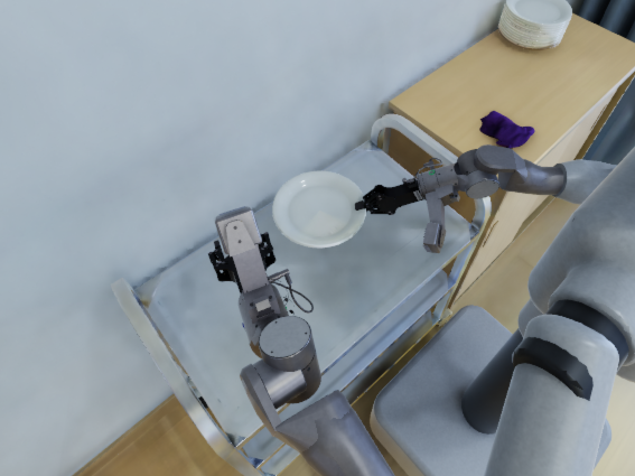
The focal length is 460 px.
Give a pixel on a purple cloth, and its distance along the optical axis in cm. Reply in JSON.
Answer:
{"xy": [507, 130], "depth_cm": 112.3}

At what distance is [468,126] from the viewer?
1175 mm

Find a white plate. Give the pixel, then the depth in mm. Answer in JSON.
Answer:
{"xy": [301, 213], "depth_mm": 1003}

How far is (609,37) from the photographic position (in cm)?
136.2

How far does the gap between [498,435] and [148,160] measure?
27.69 inches

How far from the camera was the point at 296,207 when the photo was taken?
1.011 m

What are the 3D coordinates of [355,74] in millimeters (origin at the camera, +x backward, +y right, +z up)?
(-1086, 94, 404)

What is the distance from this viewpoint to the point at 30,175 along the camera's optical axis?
28.83 inches

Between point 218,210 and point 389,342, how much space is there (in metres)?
0.568

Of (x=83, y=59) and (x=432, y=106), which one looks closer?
(x=83, y=59)

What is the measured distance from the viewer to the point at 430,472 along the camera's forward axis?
1.261 m

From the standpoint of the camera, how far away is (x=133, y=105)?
759 millimetres

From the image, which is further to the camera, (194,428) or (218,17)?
(194,428)

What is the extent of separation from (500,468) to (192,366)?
666 mm

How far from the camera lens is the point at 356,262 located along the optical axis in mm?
1084

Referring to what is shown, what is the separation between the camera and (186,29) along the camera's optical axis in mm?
720

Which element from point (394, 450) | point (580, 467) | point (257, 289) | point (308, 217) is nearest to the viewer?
point (580, 467)

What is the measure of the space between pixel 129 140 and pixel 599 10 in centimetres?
186.6

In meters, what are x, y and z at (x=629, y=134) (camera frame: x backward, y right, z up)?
(-1.815, 1.321, 0.439)
